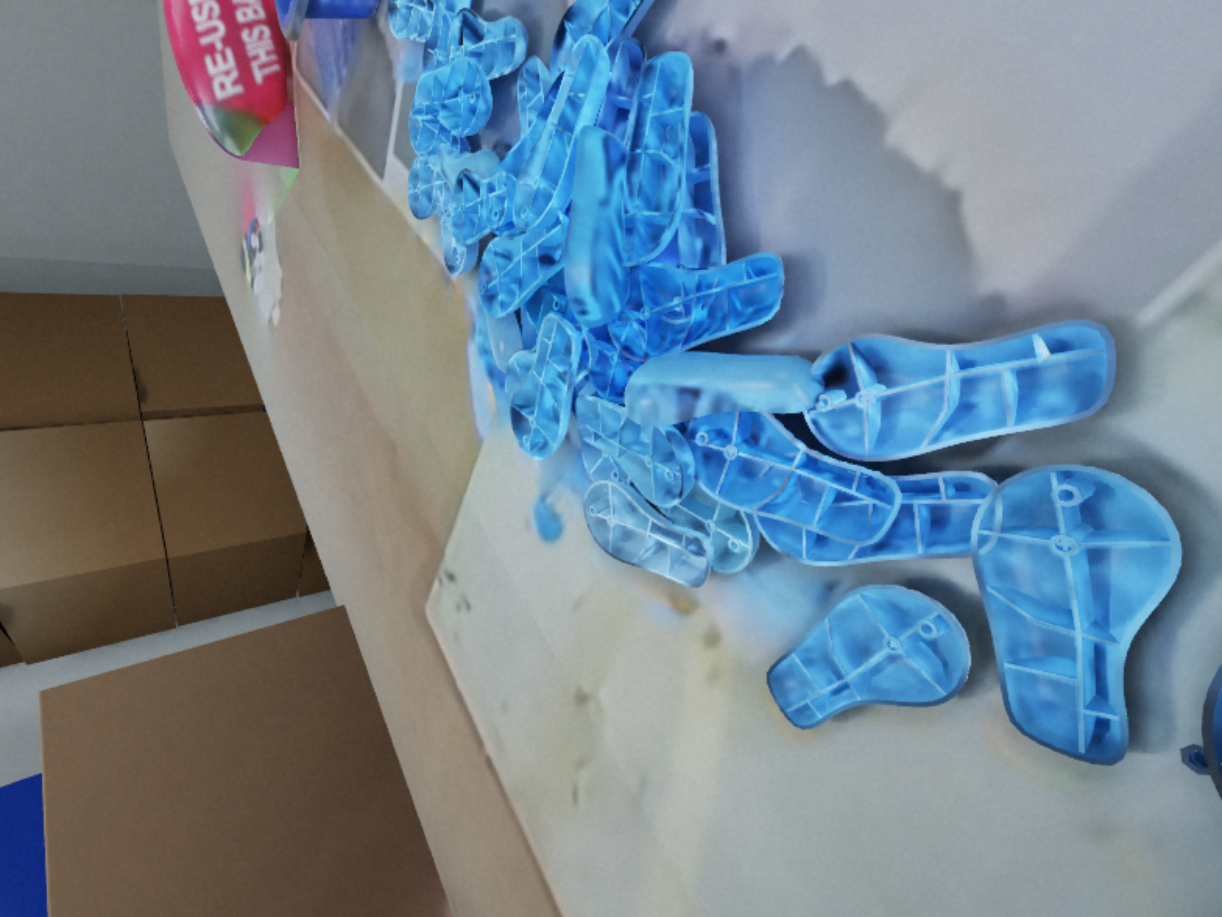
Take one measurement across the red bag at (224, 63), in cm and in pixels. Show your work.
Real size ≈ 11.5 cm
Edge pixels: (179, 73), (290, 51)
Size in pixels = √((290 - 179)² + (73 - 51)²) = 113 px
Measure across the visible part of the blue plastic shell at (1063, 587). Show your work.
Real size ≈ 7.2 cm
Edge pixels: (1022, 732), (1098, 468)
Size in pixels = √((1098 - 1022)² + (732 - 468)²) = 275 px
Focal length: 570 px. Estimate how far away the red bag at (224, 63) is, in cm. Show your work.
Distance = focal length × real size / size in pixels = 570 × 11.5 / 113 = 58.0 cm
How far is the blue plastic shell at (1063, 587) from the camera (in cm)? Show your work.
Distance = focal length × real size / size in pixels = 570 × 7.2 / 275 = 14.9 cm
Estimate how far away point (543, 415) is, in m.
0.275
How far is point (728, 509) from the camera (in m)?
0.219
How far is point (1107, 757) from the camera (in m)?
0.137
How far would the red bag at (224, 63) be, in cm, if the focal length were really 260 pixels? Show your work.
Distance = focal length × real size / size in pixels = 260 × 11.5 / 113 = 26.5 cm
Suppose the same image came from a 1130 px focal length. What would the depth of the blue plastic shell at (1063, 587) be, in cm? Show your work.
Distance = focal length × real size / size in pixels = 1130 × 7.2 / 275 = 29.6 cm
